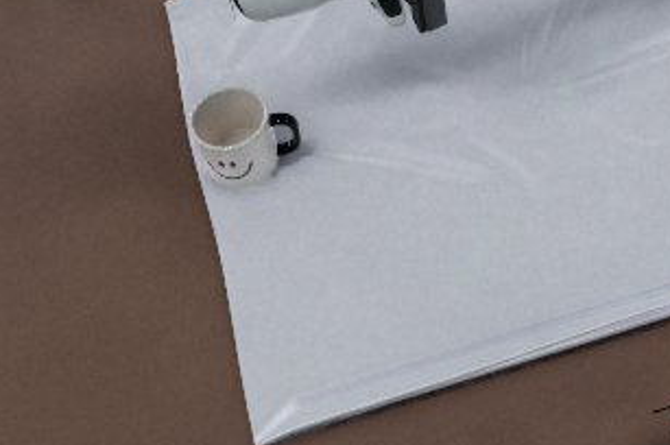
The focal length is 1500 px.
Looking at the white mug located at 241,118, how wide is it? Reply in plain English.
I'd put it at 0.12 meters.

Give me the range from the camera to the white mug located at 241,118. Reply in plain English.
1.85 meters or so.

